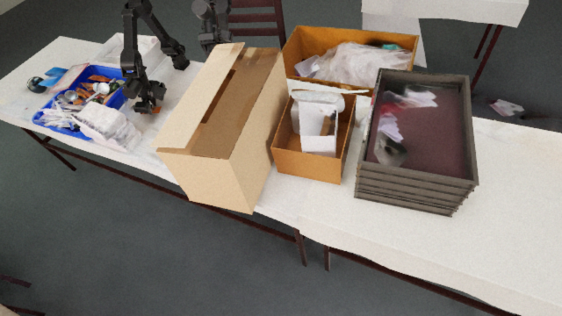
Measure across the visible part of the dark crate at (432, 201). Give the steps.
Physical size ~ 46.8 cm
Edges: (411, 209), (438, 72)
Apparent size = sqrt((438 - 411)**2 + (209 - 72)**2) = 140 px
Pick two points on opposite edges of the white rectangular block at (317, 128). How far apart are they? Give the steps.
Physical size ~ 11.5 cm
Edges: (299, 128), (337, 130)
Apparent size = sqrt((337 - 299)**2 + (130 - 128)**2) = 38 px
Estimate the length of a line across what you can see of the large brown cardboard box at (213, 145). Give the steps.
Physical size ~ 56.7 cm
Edges: (199, 202), (239, 42)
Apparent size = sqrt((239 - 199)**2 + (202 - 42)**2) = 165 px
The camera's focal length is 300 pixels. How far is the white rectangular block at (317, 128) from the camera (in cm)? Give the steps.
Distance = focal length * physical size / apparent size = 300 * 11.5 / 38 = 90.8 cm
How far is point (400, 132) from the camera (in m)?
0.90
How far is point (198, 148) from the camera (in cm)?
81.8
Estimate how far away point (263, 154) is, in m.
1.04
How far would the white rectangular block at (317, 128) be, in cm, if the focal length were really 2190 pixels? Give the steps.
Distance = focal length * physical size / apparent size = 2190 * 11.5 / 38 = 662.8 cm
